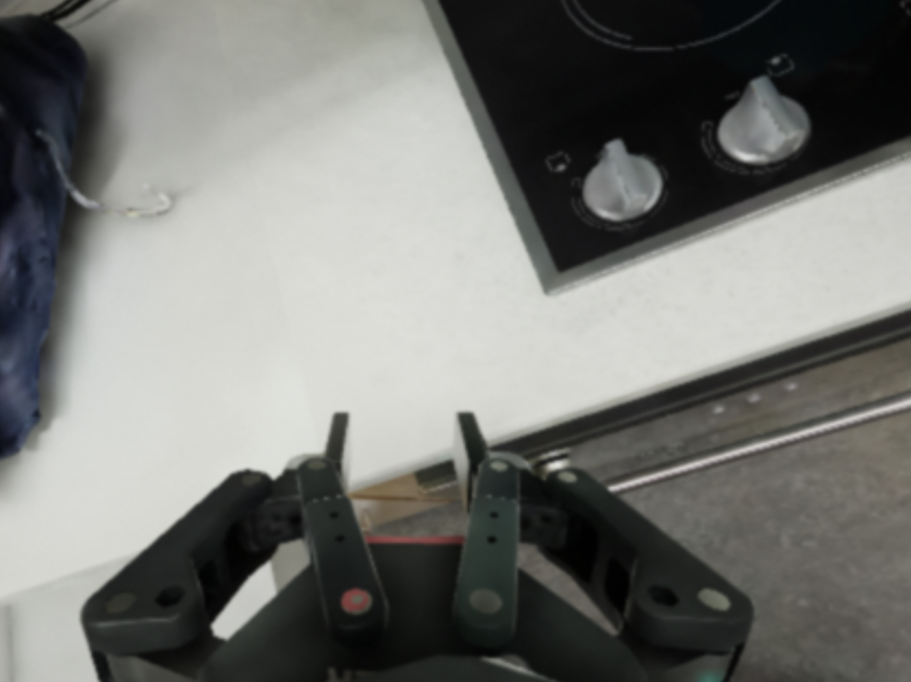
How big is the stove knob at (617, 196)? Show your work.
Real size ≈ 4.2 cm
Endpoints: (604, 219), (640, 156)
Size in the image = √((640 − 604)² + (219 − 156)²) = 73 px
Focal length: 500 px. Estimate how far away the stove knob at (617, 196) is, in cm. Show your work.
Distance from the camera = focal length × real size ÷ size in the image = 500 × 4.2 ÷ 73 = 28.8 cm
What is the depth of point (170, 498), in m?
0.35
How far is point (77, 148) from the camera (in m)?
0.46
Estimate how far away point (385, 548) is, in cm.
12.2
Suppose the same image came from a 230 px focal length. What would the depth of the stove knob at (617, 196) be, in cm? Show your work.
Distance from the camera = focal length × real size ÷ size in the image = 230 × 4.2 ÷ 73 = 13.2 cm
